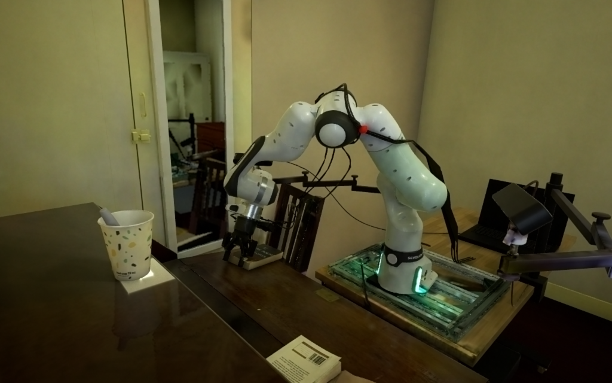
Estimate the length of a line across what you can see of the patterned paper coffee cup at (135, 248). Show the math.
Real span ≈ 13.1 cm
Endpoints: (123, 210), (144, 277)
Span in pixels = sqrt((144 - 123)^2 + (277 - 210)^2) = 70 px
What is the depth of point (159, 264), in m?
0.691
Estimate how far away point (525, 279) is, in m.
1.278
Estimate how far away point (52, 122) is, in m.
1.275
